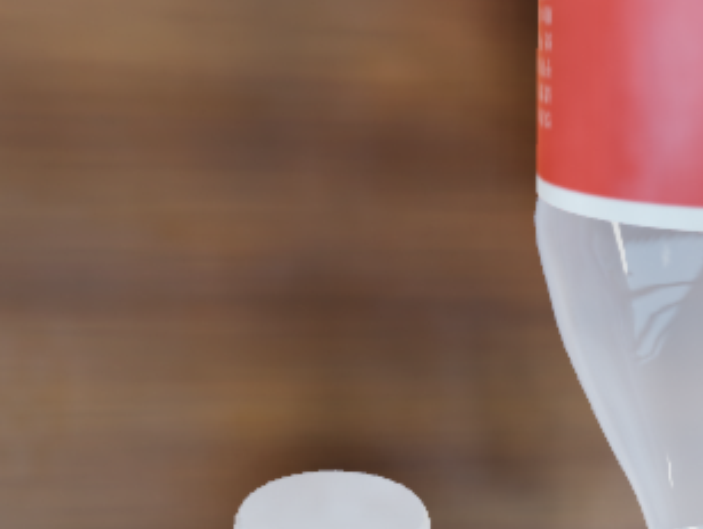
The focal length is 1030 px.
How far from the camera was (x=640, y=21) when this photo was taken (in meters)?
0.13

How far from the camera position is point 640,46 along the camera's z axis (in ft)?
0.42

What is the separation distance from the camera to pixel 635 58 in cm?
13.0

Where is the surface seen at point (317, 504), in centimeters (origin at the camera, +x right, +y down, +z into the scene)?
(-0.5, 3.8, 15.9)

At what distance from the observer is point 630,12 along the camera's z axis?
12.9 cm

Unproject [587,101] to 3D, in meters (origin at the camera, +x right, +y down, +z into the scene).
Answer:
(0.032, -0.022, 0.138)

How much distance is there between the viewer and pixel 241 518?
15.6cm

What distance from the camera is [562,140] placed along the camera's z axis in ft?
0.47

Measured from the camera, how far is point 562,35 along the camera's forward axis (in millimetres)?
142

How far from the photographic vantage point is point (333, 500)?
0.16m

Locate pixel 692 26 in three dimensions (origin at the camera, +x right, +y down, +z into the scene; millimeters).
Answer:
(41, -29, 124)

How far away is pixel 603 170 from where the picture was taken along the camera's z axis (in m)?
0.14
